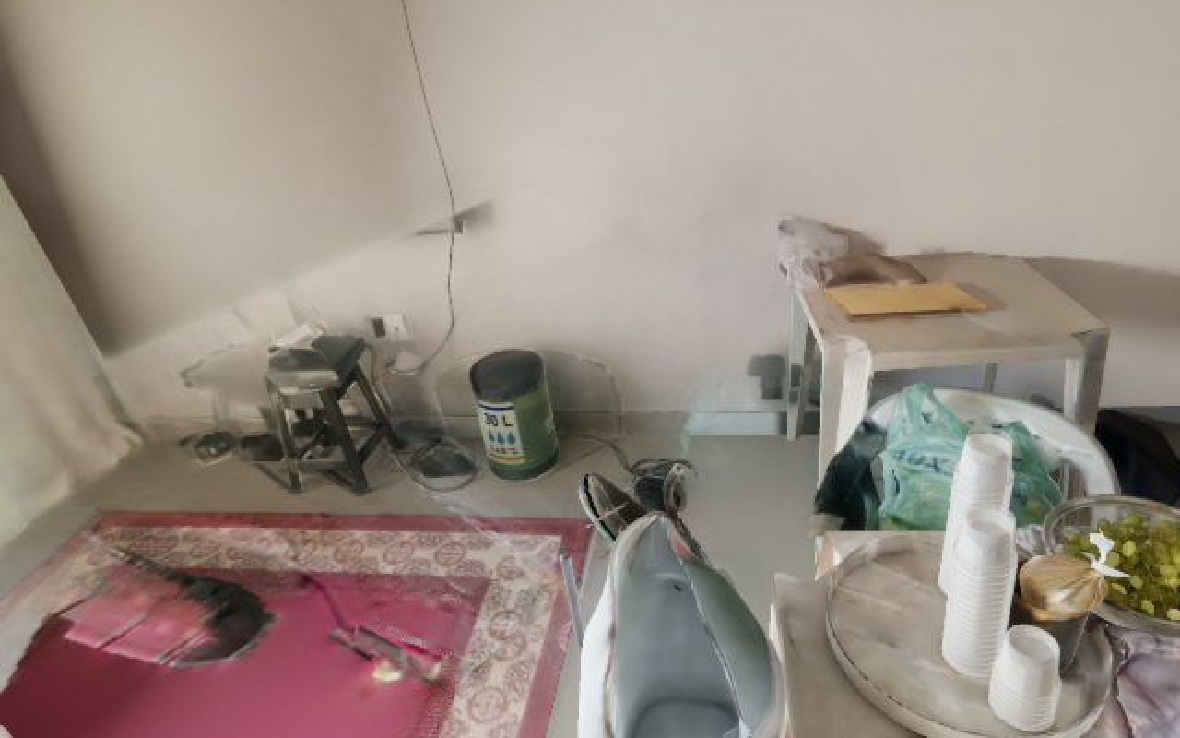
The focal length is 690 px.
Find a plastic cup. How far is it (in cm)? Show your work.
Location: (987, 530)
Endpoints: (985, 501), (985, 571)
Size in pixels = 571 - 501 = 70 px
Actual size: about 8.8 cm
Depth = focal length * actual size / size in pixels = 690 * 8.8 / 70 = 86.7 cm
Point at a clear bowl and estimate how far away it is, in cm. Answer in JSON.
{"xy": [1055, 519], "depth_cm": 108.8}
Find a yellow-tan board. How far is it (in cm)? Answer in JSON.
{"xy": [930, 297], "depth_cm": 197.9}
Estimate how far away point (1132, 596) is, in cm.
102.3
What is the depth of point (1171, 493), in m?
2.155
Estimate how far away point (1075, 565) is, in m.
0.905
